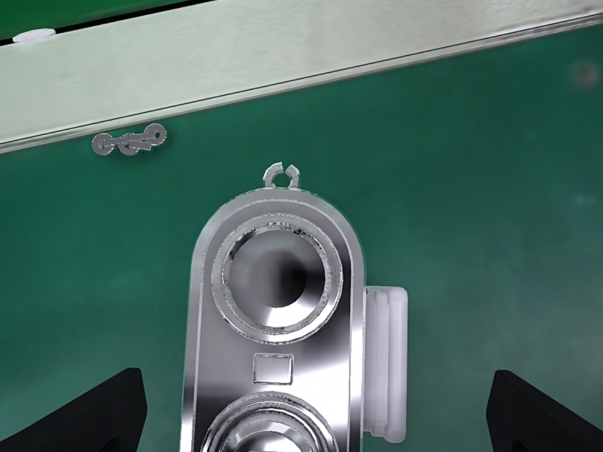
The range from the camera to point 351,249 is 95 mm.
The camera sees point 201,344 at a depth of 95 mm.
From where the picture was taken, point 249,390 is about 93 mm away.
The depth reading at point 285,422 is 89 mm.
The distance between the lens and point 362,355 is 93 mm.
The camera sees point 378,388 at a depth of 101 mm.
